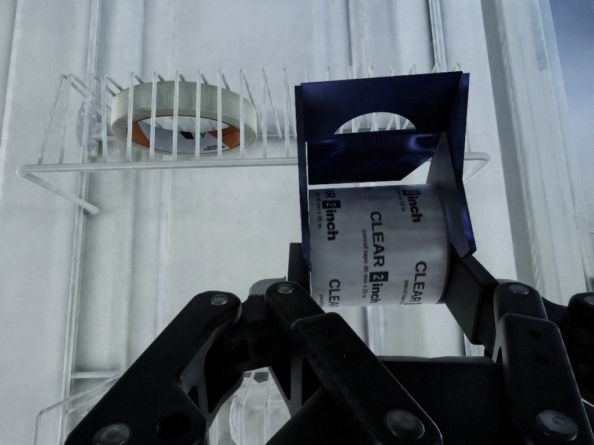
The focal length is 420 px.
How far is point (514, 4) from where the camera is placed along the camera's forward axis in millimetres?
440

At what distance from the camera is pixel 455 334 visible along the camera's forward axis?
33.8cm

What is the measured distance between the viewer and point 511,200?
16.28 inches

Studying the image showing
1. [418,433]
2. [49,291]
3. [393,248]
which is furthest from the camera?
[49,291]

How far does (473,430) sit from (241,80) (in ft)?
0.737

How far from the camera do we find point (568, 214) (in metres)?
0.392

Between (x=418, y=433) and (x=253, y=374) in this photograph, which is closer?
(x=418, y=433)

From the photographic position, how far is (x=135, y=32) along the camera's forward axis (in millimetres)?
398

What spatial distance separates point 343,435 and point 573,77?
83.5cm

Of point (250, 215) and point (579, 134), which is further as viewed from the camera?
point (579, 134)

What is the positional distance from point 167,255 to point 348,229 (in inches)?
9.49

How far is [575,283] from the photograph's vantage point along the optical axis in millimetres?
380

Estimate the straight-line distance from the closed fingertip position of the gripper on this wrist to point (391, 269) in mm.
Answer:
18

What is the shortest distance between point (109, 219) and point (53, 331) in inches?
3.91

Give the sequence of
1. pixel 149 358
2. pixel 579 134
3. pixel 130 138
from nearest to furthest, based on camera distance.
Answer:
1. pixel 149 358
2. pixel 130 138
3. pixel 579 134

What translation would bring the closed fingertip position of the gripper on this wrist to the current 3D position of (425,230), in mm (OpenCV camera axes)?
(16, -13, -19)

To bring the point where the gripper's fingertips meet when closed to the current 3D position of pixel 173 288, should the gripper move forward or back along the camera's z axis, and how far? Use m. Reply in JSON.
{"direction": "forward", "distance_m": 0.178}

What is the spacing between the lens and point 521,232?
1.333 ft

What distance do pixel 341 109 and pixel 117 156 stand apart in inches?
11.22

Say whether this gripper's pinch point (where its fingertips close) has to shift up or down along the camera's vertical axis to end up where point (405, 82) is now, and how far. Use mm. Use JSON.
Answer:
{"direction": "up", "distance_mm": 61}

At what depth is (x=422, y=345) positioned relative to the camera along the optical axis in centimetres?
33.6

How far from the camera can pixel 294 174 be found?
0.369 metres

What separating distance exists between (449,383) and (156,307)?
1.001ft

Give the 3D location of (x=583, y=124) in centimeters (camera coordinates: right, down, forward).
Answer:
(47.3, -16.1, 69.7)

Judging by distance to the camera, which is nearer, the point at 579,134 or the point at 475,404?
the point at 475,404

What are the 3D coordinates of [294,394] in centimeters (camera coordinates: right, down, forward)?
(-0.1, 4.3, 10.6)

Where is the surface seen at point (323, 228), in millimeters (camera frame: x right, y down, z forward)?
(10, 2, 154)
